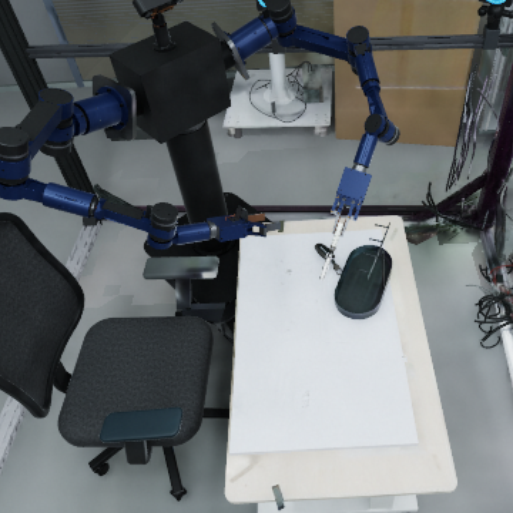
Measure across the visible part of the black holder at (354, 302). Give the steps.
Physical size ~ 16.3 cm
Edge pixels: (345, 262), (390, 277)
Size in pixels = sqrt((390 - 345)**2 + (277 - 262)**2) = 47 px
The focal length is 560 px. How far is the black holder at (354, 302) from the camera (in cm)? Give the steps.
Distance = focal length * physical size / size in pixels = 560 * 16.3 / 47 = 194.2 cm
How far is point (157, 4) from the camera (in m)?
1.53
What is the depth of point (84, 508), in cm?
202.5
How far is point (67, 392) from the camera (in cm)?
185.6
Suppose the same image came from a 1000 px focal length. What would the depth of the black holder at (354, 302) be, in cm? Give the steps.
Distance = focal length * physical size / size in pixels = 1000 * 16.3 / 47 = 346.8 cm
